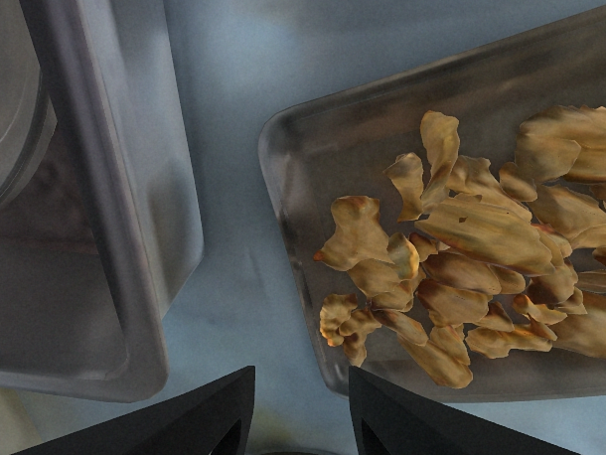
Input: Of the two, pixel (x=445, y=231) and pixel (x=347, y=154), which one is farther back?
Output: Pixel (x=347, y=154)
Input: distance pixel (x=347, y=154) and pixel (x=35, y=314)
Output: 0.228 m
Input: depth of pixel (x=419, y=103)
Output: 0.112 m
